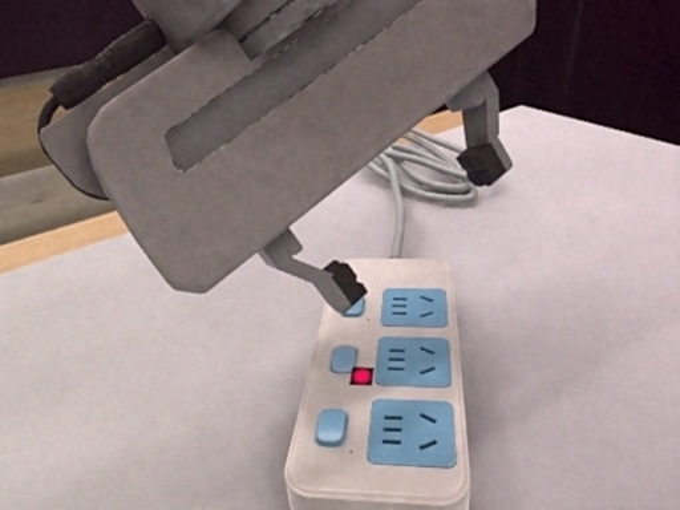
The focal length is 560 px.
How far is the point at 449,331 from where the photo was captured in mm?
282

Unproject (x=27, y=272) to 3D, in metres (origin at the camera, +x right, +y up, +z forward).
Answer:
(-0.234, -0.013, 0.422)

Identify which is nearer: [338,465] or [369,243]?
[338,465]

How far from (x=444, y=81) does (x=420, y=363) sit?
0.126m

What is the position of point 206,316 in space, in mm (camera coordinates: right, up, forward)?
(-85, -39, 357)

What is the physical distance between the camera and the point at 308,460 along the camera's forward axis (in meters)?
0.221

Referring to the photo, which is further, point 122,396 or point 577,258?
point 577,258

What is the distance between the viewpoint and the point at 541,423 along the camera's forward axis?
0.871ft

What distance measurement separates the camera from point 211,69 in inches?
7.95

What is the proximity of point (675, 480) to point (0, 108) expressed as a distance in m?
1.630

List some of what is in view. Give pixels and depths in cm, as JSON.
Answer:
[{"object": "grey coiled power cord", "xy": [437, 193], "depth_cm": 47.4}]

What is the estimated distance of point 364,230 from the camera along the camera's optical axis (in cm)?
43.9

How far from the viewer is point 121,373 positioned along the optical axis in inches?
12.48

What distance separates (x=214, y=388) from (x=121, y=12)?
4.772 feet

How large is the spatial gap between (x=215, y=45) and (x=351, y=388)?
0.153 m

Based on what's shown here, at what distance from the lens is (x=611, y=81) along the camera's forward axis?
4.506ft

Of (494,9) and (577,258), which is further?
(577,258)

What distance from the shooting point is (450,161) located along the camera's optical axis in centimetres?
52.4
